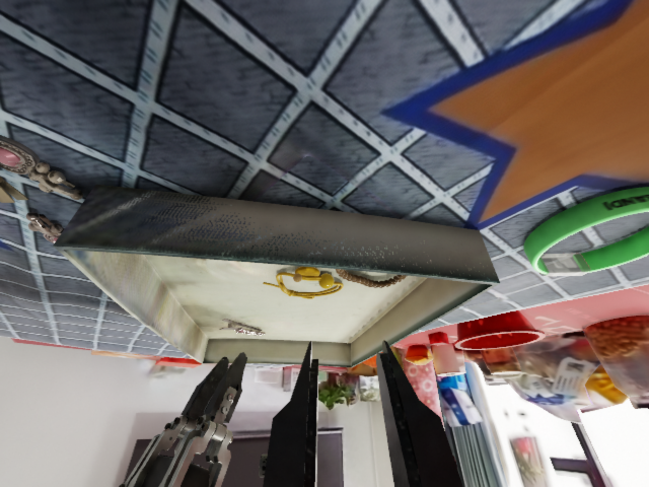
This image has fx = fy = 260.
**Question:** Which way should I jog the tool to line it up with the pink heart earring at pixel x=21, y=154, left or right? Answer in a sentence.
**Answer:** To bring the tool in line with the pink heart earring at pixel x=21, y=154, nudge it left.

**Question:** lateral offset of the green bangle from the gripper fingers? I need it in meters. Answer in a sentence.
**Answer:** The sideways correction needed to align the end effector with the green bangle is 0.133 metres right.

**Question:** Are the jaws nearer point x=149, y=299 or point x=460, y=228? Answer in a sentence.
**Answer:** Of point x=149, y=299 and point x=460, y=228, the one the claw is nearest to is point x=460, y=228.

**Question:** By how much, and which way, is point x=353, y=215 off to the side of the gripper? I need it in meters. Answer in a sentence.
**Answer:** The lateral shift required before the jaws line up with point x=353, y=215 is 0.005 metres right.

